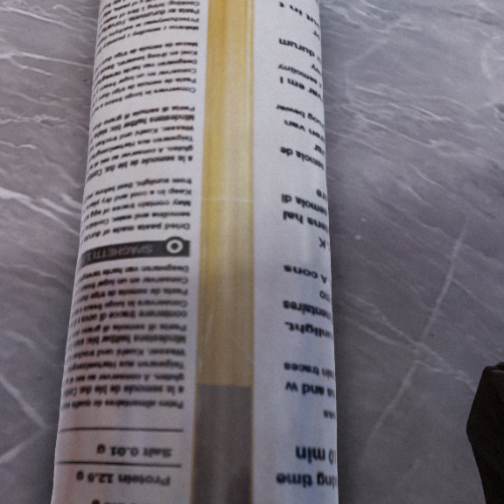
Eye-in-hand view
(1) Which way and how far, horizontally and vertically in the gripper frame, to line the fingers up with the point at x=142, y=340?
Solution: 1.4 cm left, 1.0 cm down.
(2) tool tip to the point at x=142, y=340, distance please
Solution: 3.5 cm.
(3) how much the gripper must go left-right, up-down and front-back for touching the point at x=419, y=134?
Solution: 6.6 cm right, 1.3 cm up, 10.8 cm forward.
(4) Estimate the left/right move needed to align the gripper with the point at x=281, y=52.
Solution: 1.9 cm right.
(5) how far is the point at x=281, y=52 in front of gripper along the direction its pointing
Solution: 9.1 cm.
